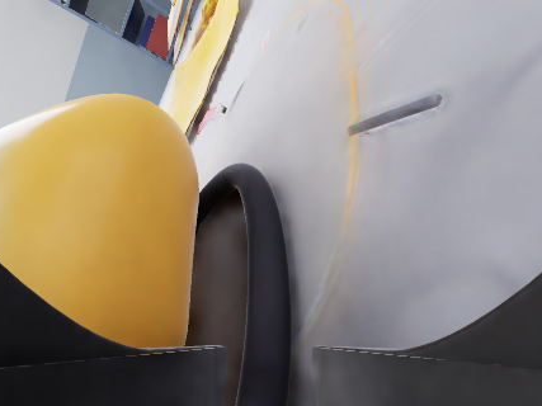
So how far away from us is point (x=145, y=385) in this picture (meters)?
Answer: 0.04 meters
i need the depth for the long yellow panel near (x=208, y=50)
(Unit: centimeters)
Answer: 59 centimeters
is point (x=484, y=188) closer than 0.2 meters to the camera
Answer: Yep
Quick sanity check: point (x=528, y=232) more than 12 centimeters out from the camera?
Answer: Nope
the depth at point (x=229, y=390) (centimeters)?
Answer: 15 centimeters
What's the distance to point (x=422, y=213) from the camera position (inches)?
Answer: 4 inches
